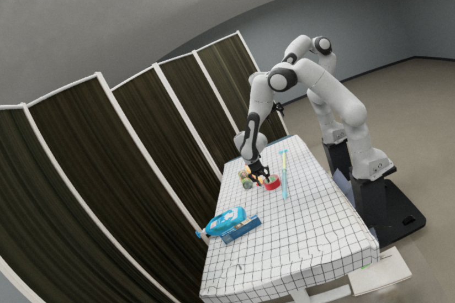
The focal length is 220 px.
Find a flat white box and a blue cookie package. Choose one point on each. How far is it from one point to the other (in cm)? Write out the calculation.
Flat white box: at (387, 267), depth: about 98.6 cm
Blue cookie package: at (238, 231), depth: about 101.1 cm
Offset across the image: about 96.6 cm
Depth offset = 101.1 - 98.6 = 2.5 cm
Straight-line distance = sqrt(offset across the image^2 + depth offset^2) = sqrt(96.6^2 + 2.5^2) = 96.6 cm
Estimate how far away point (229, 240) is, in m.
1.019
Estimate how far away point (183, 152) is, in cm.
179.9
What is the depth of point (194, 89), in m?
1.833
